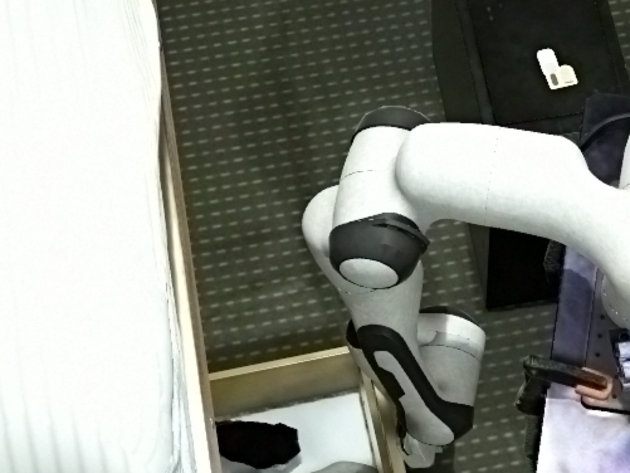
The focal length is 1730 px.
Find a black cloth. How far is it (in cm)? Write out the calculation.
Location: (254, 448)
Edge pixels: (255, 469), (258, 421)
Apparent span = sqrt((258 - 255)^2 + (469 - 421)^2) = 48 px
Physical span: about 7.4 cm
Depth = focal length * physical span / apparent span = 1730 * 7.4 / 48 = 266.7 cm
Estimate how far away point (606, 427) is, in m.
2.024
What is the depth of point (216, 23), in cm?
318.3
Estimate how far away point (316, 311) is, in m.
2.913
